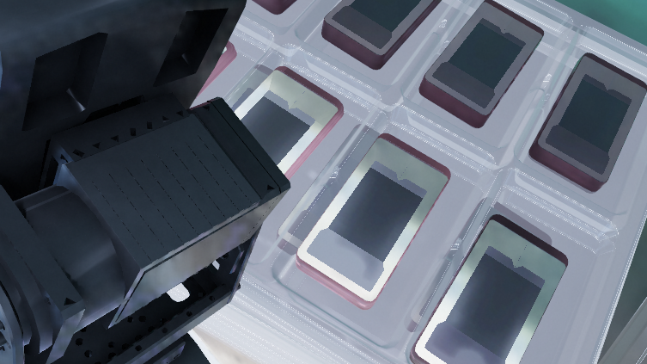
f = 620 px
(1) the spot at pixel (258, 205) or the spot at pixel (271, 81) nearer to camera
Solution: the spot at pixel (258, 205)
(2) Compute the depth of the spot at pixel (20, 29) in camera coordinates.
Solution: approx. 14.0cm
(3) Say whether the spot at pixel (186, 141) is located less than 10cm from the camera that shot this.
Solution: no
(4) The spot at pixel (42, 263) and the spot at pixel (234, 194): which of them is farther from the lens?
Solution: the spot at pixel (234, 194)
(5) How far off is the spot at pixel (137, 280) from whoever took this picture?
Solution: approx. 17.9cm
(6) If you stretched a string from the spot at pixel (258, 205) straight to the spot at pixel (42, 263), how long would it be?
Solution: approx. 6.7cm
